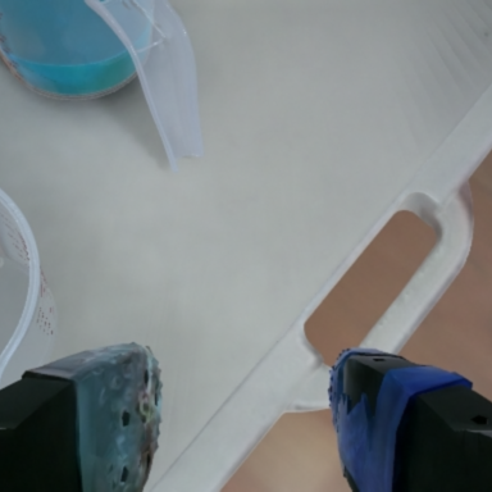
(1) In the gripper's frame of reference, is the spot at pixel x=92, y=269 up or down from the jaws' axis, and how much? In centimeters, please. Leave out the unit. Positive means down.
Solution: +4.7
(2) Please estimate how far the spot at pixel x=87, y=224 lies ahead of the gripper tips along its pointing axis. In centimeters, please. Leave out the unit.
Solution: 17.8
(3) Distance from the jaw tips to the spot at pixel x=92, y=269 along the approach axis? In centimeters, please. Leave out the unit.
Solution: 16.4
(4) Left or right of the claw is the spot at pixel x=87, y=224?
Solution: left
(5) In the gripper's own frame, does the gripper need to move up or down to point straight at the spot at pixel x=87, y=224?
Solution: down
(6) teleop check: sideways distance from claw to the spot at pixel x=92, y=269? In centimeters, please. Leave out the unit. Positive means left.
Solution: +8.0
